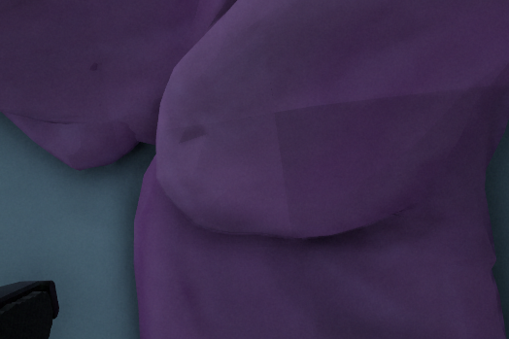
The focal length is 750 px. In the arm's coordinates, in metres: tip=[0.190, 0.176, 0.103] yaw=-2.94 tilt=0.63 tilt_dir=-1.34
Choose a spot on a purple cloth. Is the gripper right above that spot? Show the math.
Purple cloth: pixel (269, 54)
Spot straight below the gripper: (345, 306)
Offset right in the picture ≈ -0.012 m
Offset up in the picture ≈ 0.037 m
Picture right, in the arm's axes = (cos(yaw), sin(yaw)) = (cos(-2.94), sin(-2.94)) = (-0.980, -0.200)
Picture up, in the arm's axes = (-sin(yaw), cos(yaw)) = (0.200, -0.980)
Move = offset right × picture right + offset up × picture up = -0.012 × (-0.980, -0.200) + 0.037 × (0.200, -0.980) = (0.019, -0.034) m
Goal = tip + move = (0.190, 0.176) + (0.019, -0.034) = (0.209, 0.142) m
Length of the move = √(0.019² + (-0.034)²) = 0.039 m
Lined up (within 0.02 m)? 0.039 ≥ 0.02, so no
